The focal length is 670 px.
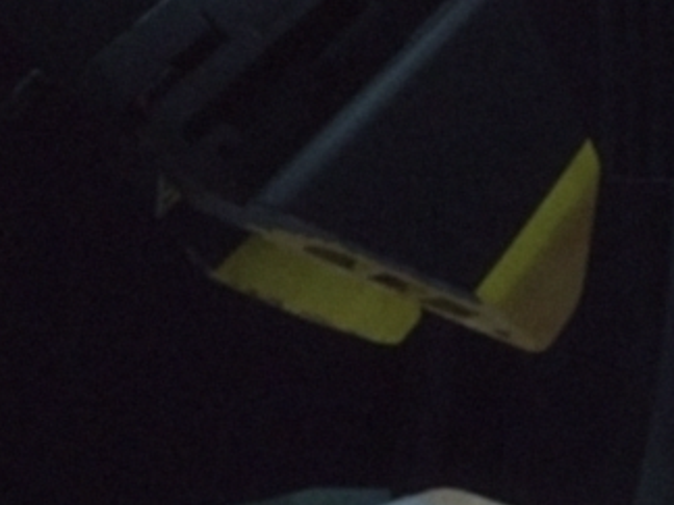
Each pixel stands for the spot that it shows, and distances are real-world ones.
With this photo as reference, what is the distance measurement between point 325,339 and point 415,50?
1432 millimetres

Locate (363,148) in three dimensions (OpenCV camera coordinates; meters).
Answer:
(0.004, -0.015, 0.097)

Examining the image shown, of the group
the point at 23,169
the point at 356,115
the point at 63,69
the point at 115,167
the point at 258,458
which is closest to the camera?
the point at 356,115

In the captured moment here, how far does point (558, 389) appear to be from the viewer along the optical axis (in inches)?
55.49

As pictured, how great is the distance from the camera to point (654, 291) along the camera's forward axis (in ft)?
4.882

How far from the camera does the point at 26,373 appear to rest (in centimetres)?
104.1

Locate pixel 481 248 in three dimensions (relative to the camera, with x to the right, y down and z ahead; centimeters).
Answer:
(2.2, 0.0, 10.2)

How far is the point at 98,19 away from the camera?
132mm

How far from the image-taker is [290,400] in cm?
144.5

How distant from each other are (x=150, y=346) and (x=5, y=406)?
0.300 metres

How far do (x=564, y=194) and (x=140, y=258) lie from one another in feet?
3.761

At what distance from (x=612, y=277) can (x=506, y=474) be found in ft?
1.781

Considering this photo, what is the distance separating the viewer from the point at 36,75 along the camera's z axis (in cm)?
15.3

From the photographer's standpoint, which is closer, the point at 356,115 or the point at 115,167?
the point at 356,115

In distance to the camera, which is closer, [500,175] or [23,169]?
[500,175]

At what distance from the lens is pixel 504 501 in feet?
4.747

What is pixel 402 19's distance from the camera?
108 mm

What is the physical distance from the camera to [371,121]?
0.097 meters

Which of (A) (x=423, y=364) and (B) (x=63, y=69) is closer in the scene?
(B) (x=63, y=69)

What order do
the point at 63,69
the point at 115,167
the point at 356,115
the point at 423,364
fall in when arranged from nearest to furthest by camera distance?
the point at 356,115 < the point at 63,69 < the point at 115,167 < the point at 423,364

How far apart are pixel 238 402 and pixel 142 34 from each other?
130.9cm

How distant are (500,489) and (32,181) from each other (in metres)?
1.182

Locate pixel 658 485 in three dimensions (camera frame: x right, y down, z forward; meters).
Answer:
(0.884, 0.653, 1.630)
